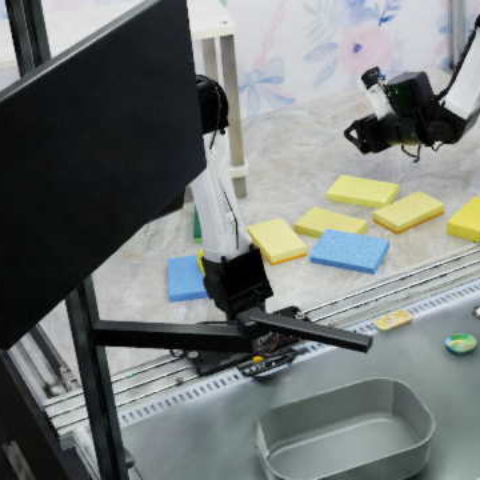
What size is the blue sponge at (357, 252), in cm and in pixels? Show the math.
Actual span ≈ 12.4 cm
Edge pixels: (316, 244), (383, 257)
Apparent span = √((383 - 316)² + (257 - 244)²) = 68 px
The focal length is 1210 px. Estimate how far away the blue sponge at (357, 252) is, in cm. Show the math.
Distance from the camera = focal length · actual span / apparent span = 1210 · 12.4 / 68 = 220.6 cm
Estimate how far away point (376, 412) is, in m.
1.72
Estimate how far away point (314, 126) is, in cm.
256.8
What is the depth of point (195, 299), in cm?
200.4
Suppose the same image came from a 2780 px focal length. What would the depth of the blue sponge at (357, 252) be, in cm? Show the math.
Distance from the camera = focal length · actual span / apparent span = 2780 · 12.4 / 68 = 506.9 cm
